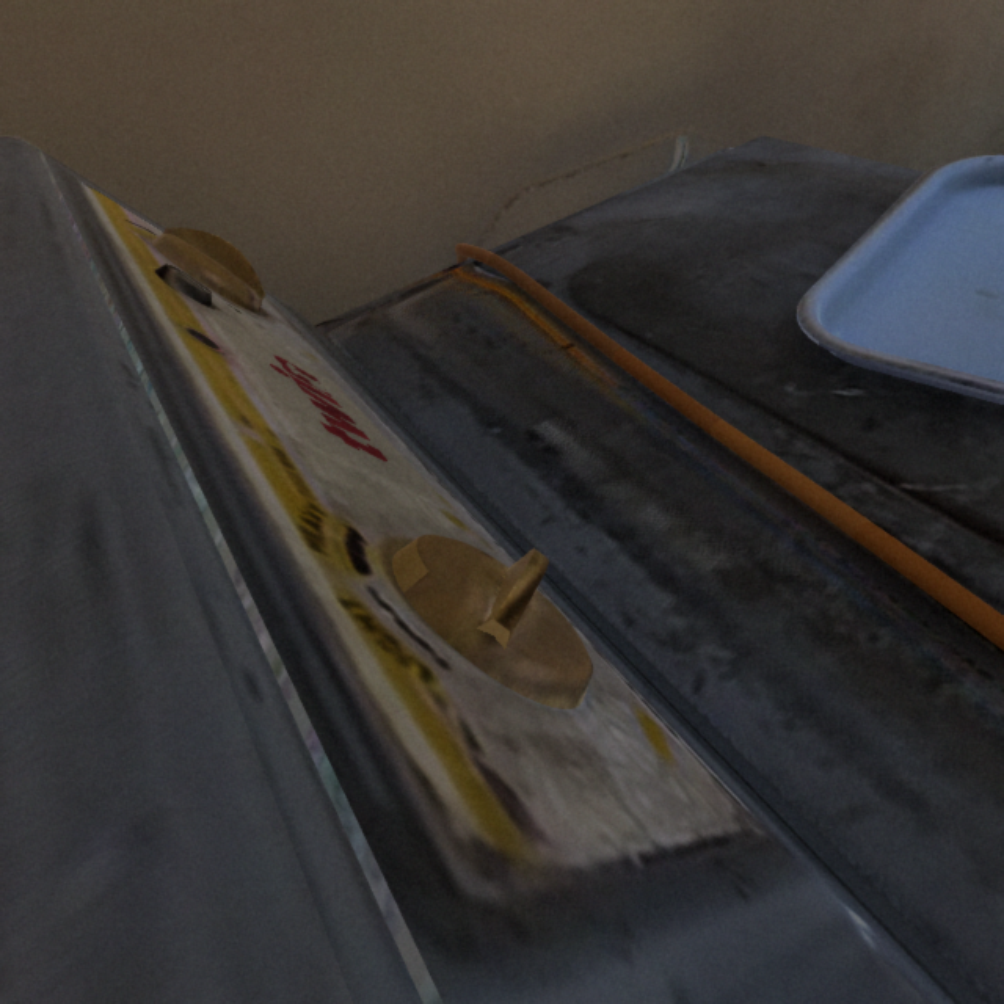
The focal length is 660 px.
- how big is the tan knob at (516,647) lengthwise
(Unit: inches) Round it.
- Approximately 2 inches.
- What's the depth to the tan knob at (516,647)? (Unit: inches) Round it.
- Approximately 5 inches.
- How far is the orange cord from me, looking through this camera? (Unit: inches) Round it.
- Approximately 9 inches.
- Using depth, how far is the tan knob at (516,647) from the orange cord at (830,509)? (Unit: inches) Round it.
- Approximately 6 inches.
